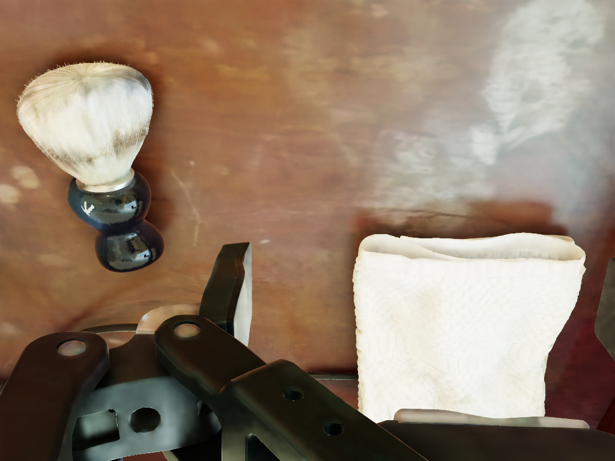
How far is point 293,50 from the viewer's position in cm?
30.6

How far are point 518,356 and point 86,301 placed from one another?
0.850 ft

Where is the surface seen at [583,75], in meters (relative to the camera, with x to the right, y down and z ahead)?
(0.131, -0.074, 0.310)

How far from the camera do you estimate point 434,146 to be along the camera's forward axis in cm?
33.3

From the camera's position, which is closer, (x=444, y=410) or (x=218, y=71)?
(x=444, y=410)

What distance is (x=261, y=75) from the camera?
0.31 m

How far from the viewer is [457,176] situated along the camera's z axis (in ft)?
1.12

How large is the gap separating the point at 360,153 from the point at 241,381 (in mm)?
252

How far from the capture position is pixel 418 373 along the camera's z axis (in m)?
0.40

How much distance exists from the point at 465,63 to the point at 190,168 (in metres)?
0.15

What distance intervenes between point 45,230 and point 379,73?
0.20m

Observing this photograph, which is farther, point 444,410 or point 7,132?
point 7,132

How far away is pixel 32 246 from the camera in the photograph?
0.38 m

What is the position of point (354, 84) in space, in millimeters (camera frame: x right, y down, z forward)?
(23, -70, 315)

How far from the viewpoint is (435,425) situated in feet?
0.32

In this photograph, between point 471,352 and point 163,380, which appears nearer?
point 163,380

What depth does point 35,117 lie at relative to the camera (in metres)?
0.28
